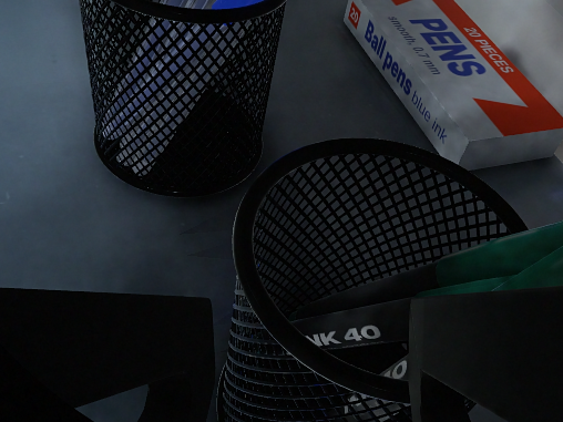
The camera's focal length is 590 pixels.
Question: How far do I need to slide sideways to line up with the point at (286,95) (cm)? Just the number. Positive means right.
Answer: -3.0

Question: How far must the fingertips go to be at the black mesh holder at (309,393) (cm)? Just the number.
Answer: 14.1

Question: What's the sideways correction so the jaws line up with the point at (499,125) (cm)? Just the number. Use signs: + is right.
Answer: 9.2

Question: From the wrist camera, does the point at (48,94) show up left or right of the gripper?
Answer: left

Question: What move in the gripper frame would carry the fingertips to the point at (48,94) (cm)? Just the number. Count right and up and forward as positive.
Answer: (-14.9, 3.4, 22.6)

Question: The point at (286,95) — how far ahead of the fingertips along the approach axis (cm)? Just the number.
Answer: 27.1

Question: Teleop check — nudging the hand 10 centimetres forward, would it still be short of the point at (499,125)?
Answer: Yes.

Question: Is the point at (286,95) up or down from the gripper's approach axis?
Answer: up

